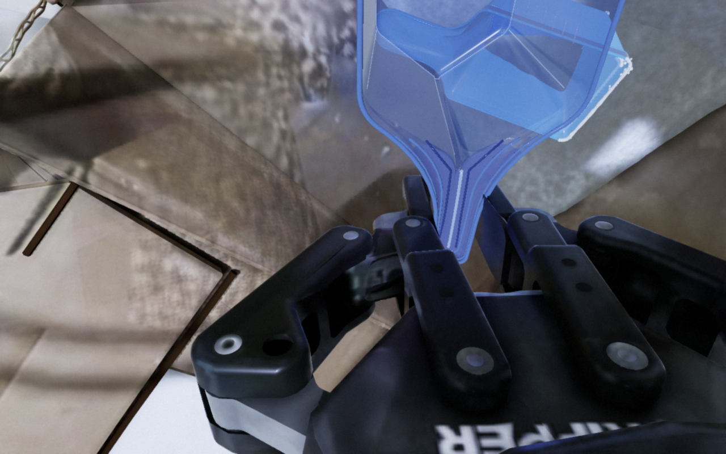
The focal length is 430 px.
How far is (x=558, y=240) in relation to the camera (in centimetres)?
11.0

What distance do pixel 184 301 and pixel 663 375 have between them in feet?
0.424

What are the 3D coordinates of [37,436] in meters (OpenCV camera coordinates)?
(-0.101, 0.065, 0.133)

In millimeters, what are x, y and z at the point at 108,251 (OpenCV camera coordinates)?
(-75, 7, 125)

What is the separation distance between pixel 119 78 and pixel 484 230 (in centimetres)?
12.6

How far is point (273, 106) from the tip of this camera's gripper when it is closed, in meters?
0.079

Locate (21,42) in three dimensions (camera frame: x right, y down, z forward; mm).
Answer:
(-492, -266, 615)

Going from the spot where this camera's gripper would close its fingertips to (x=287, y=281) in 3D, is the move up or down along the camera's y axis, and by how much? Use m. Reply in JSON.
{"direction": "down", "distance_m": 0.024}

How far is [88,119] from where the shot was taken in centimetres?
11.7

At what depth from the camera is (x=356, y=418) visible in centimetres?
7.0

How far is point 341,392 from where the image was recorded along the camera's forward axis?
2.94 inches

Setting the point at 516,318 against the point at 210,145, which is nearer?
the point at 516,318

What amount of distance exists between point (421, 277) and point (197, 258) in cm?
8.1

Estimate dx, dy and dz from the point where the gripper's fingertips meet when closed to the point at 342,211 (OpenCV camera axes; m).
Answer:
(-0.042, 0.004, 0.027)

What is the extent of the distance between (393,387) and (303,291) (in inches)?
1.29

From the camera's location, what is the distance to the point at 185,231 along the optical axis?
0.128 m

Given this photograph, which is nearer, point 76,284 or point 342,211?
point 76,284

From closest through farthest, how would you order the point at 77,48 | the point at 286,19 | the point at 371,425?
the point at 371,425
the point at 77,48
the point at 286,19

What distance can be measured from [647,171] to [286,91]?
0.232 meters

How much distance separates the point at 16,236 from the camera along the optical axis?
11.4 cm

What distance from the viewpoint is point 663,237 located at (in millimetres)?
110

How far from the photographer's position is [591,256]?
0.116 m

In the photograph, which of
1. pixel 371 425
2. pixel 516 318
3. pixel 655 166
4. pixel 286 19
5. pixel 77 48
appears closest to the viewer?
pixel 371 425

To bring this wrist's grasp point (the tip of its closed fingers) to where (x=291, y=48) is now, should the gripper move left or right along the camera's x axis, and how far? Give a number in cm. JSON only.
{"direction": "left", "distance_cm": 6.4}

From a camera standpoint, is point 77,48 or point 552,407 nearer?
point 552,407

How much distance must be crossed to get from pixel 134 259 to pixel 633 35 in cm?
27.0

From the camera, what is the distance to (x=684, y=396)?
2.78 inches
